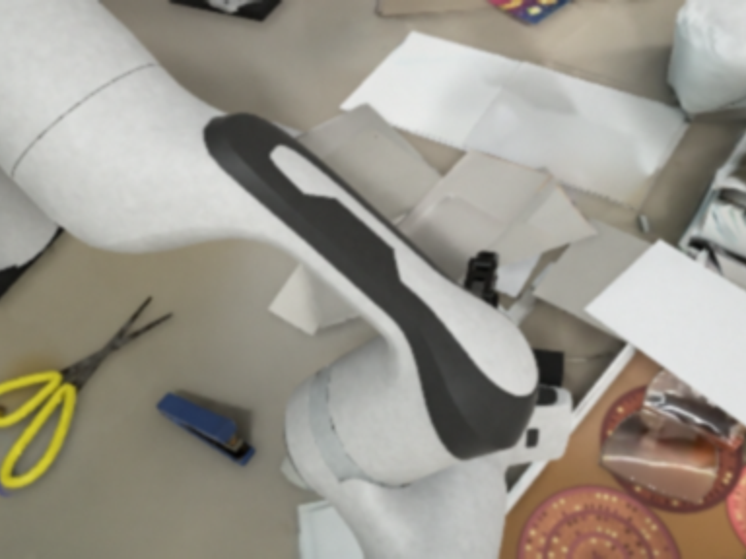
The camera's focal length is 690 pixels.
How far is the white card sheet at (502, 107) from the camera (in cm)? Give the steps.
True size ≈ 44.1 cm
Endpoints: (379, 66), (666, 162)
Size in pixels = √((666 − 379)² + (162 − 66)²) = 303 px
Distance from the camera = focal length × true size / size in pixels = 690 × 44.1 / 303 = 100.4 cm
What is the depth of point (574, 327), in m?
0.744
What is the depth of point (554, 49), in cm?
102.4
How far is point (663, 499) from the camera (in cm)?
62.1
